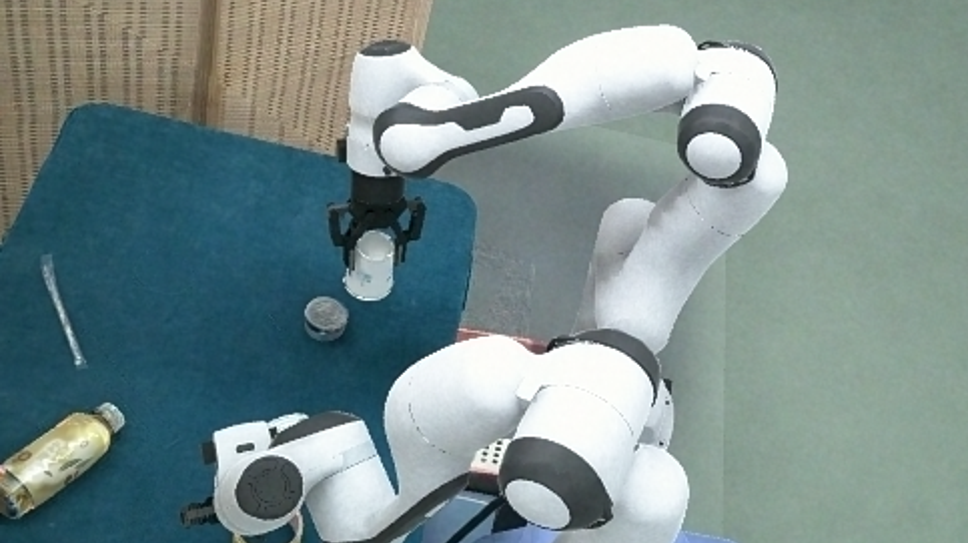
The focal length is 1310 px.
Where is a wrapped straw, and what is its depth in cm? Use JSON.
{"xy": [51, 277], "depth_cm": 200.4}
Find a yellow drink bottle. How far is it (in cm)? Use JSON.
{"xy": [53, 473], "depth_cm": 175.7}
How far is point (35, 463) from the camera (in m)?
1.750
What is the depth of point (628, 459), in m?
1.273
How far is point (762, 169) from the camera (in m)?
1.663
